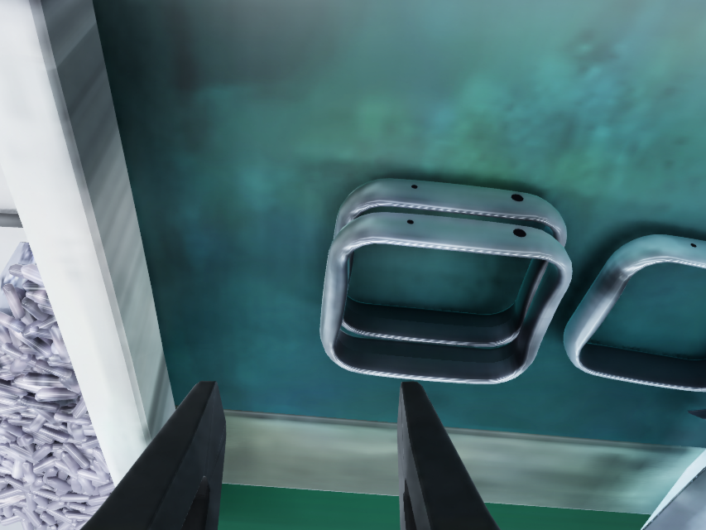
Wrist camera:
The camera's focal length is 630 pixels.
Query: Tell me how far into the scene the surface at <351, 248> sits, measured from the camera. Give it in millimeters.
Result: About 110 mm.
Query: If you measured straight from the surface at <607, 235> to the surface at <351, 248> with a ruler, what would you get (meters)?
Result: About 0.058 m.
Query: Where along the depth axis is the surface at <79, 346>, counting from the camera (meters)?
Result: About 0.122 m.
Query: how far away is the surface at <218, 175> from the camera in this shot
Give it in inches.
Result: About 4.9 in.
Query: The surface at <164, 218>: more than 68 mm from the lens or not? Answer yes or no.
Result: Yes.
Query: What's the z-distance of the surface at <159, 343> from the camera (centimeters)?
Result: About 15.2 cm.
